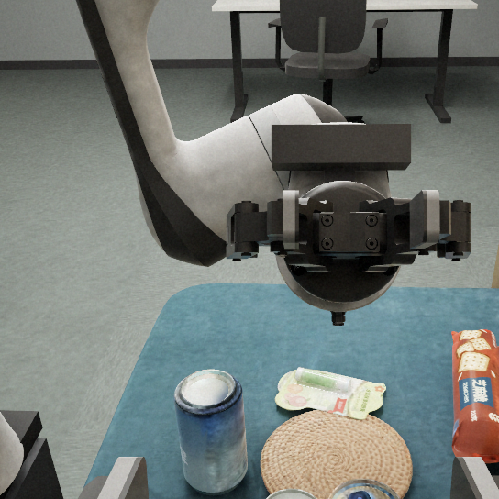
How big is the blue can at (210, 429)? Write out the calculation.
Real span: about 12.3 cm
Endpoints: (206, 369), (215, 495)
Span in the image = sqrt((215 - 206)^2 + (495 - 369)^2) = 126 px
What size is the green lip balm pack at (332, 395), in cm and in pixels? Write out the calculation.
Real span: about 12.5 cm
Endpoints: (278, 385), (381, 405)
Span in the image = sqrt((381 - 278)^2 + (405 - 385)^2) = 105 px
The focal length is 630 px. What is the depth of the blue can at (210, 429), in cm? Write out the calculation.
Depth = focal length * real span / span in the image = 630 * 12.3 / 126 = 61.5 cm
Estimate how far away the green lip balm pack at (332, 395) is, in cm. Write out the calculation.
Depth = focal length * real span / span in the image = 630 * 12.5 / 105 = 75.0 cm
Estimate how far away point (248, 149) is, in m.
0.49
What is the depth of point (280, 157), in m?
0.41
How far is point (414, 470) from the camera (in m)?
0.65
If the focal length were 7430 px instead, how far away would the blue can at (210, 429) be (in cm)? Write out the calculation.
Depth = focal length * real span / span in the image = 7430 * 12.3 / 126 = 725.3 cm
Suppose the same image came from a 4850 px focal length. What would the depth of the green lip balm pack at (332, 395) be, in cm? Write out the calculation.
Depth = focal length * real span / span in the image = 4850 * 12.5 / 105 = 577.4 cm
